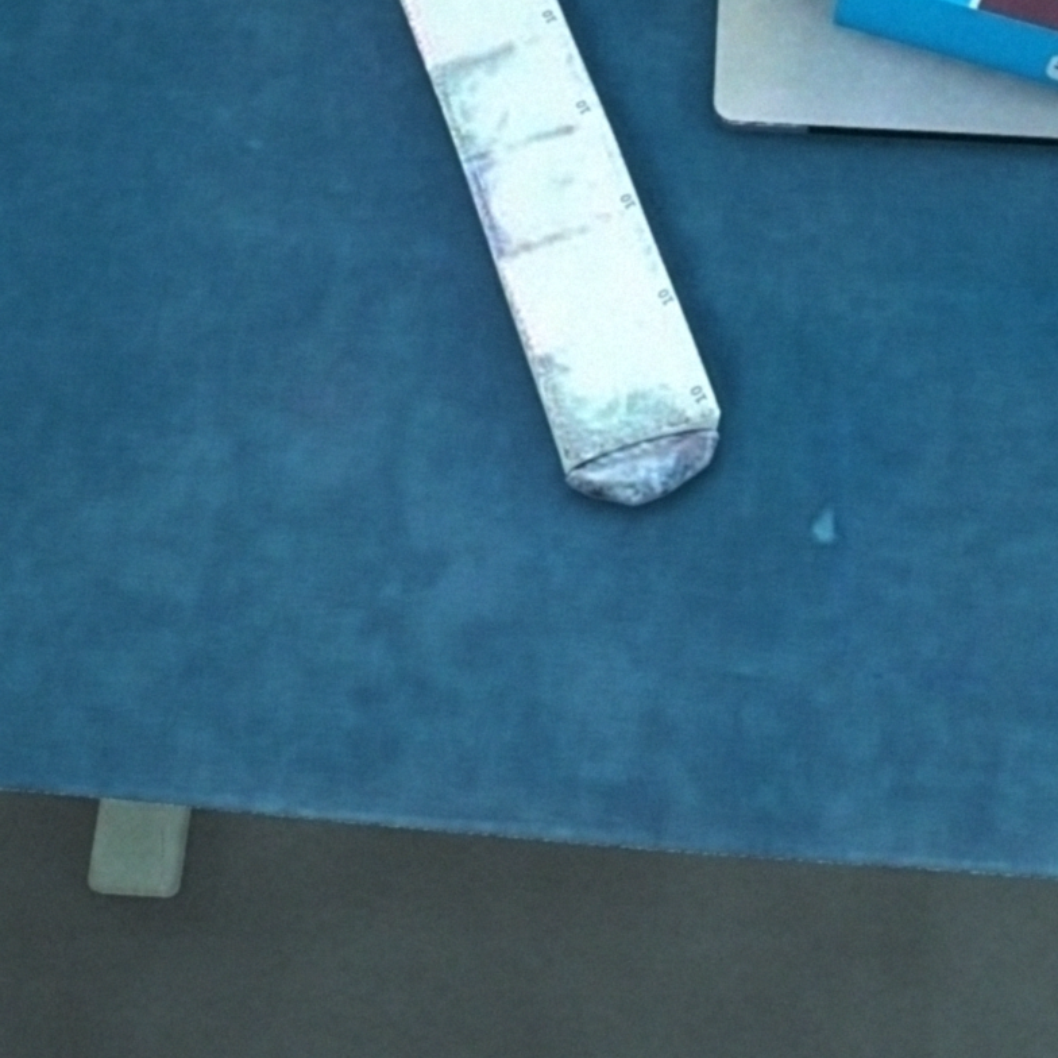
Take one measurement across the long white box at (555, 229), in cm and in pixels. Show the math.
Physical size ~ 7.8 cm
Edges: (491, 252), (639, 201)
Size in pixels = sqrt((639 - 491)**2 + (252 - 201)**2) = 157 px
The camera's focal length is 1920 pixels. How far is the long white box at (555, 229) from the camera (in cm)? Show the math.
Depth = focal length * physical size / size in pixels = 1920 * 7.8 / 157 = 95.4 cm
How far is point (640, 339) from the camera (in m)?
0.925
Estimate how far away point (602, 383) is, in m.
0.917
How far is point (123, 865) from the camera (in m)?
1.517
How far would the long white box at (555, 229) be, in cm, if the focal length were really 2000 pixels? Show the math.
Depth = focal length * physical size / size in pixels = 2000 * 7.8 / 157 = 99.4 cm
